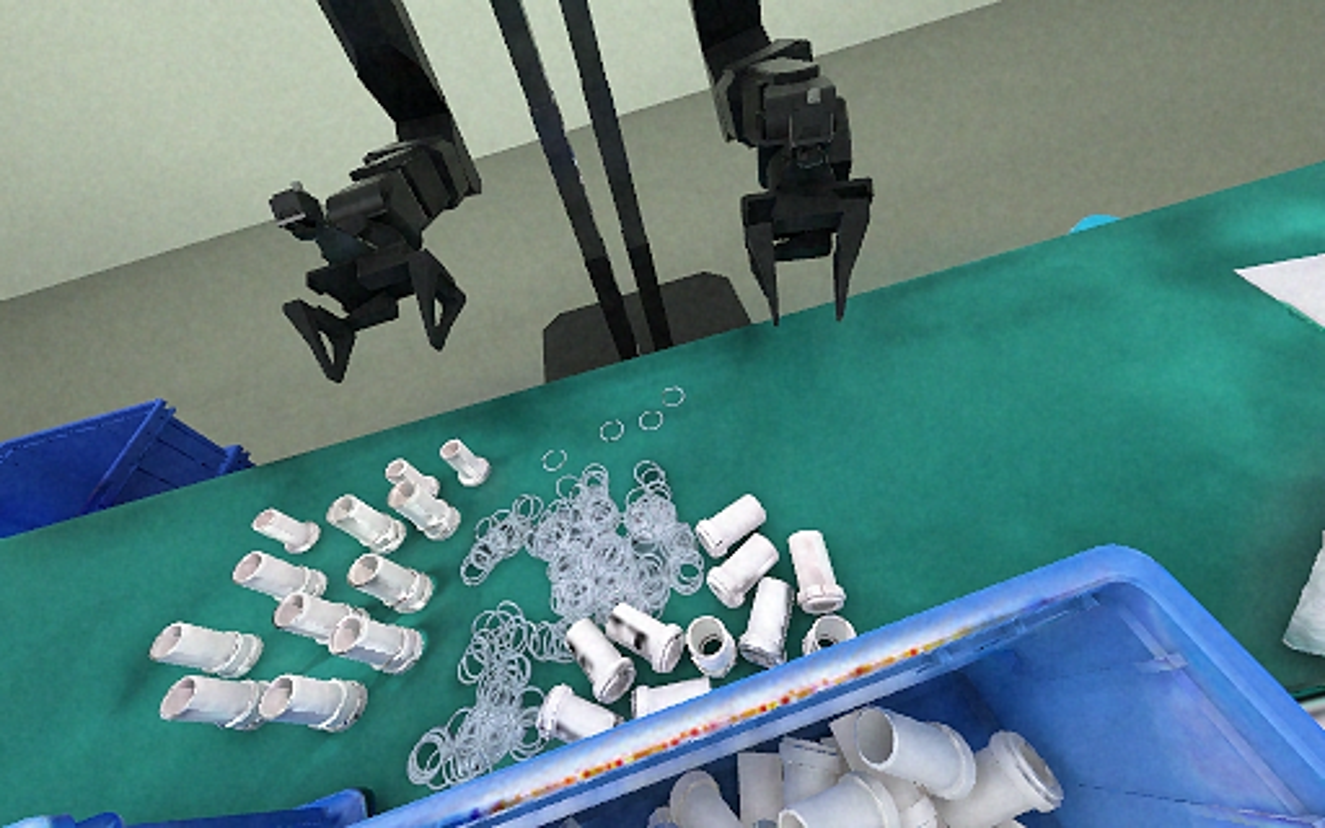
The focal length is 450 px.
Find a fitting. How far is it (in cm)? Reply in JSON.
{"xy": [399, 648], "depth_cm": 33.5}
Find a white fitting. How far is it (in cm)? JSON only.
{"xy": [723, 531], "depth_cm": 33.8}
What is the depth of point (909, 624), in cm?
15.0
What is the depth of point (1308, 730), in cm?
12.0
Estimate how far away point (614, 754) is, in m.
0.144
